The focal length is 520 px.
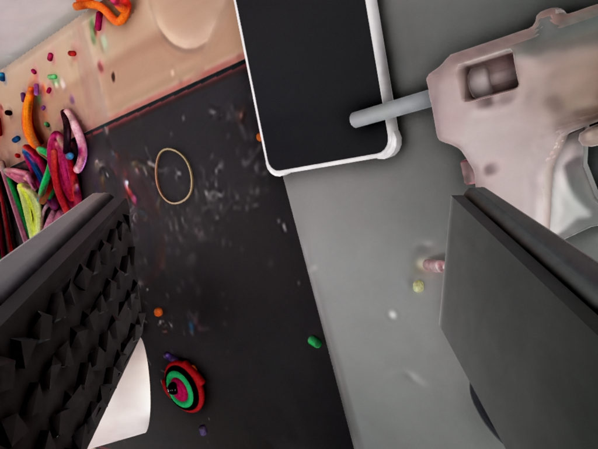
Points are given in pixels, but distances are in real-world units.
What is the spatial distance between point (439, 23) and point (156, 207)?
241 millimetres

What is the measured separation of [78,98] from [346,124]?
0.267 meters

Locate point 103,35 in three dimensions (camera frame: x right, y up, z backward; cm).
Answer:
(-14.2, 13.8, -38.3)

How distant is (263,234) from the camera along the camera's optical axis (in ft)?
1.069

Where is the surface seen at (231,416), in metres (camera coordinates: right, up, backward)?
(-0.049, -0.141, -0.384)

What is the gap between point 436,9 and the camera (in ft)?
0.725

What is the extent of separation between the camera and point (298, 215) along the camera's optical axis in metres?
0.290

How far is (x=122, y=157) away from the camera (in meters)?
0.394

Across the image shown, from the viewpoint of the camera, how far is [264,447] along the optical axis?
0.370 meters

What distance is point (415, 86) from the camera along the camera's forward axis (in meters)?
0.234

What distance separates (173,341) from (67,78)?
22.6 centimetres

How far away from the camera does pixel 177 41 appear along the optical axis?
13.34 inches

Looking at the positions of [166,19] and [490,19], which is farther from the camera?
[166,19]

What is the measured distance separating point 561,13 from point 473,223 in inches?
5.35

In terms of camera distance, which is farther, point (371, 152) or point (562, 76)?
point (371, 152)

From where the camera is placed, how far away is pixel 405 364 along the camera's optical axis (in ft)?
0.882

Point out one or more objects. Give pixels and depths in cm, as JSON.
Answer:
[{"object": "coiled pipe cleaner disc", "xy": [188, 382], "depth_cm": 39.3}, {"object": "curved orange strand", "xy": [32, 141], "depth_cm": 45.2}, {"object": "pink petal", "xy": [22, 178], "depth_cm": 48.5}]

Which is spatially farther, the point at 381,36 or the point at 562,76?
the point at 381,36
